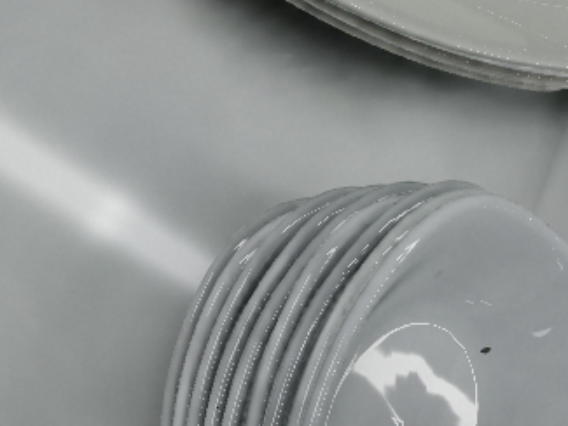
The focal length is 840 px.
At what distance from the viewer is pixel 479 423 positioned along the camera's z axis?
24.9cm

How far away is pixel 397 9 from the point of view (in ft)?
0.749

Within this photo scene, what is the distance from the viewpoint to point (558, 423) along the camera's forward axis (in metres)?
0.249

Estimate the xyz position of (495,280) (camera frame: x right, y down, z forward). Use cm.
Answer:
(5.9, 1.9, 23.1)

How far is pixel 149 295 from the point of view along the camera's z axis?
0.799 feet

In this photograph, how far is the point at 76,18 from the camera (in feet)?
0.740

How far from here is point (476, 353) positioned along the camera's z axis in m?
0.245

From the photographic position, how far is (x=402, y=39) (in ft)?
0.825

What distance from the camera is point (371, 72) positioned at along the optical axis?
0.297 meters

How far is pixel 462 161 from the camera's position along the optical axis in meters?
0.332
